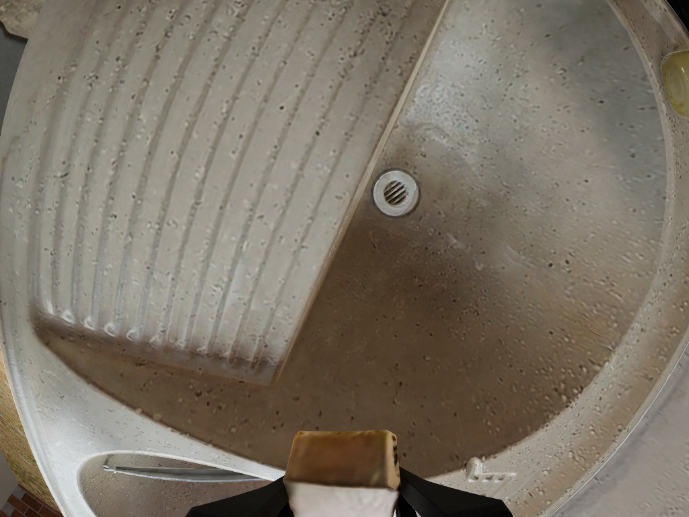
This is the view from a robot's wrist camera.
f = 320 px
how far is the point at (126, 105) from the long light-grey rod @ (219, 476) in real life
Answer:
50.5 cm
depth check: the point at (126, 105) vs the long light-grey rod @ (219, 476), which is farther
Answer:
The long light-grey rod @ (219, 476)
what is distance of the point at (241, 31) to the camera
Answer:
16.9 cm
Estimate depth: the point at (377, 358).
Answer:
35.3 cm
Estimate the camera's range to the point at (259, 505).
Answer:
7.8 cm
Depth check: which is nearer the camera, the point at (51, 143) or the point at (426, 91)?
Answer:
The point at (51, 143)
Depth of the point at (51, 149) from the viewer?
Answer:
14.7 cm
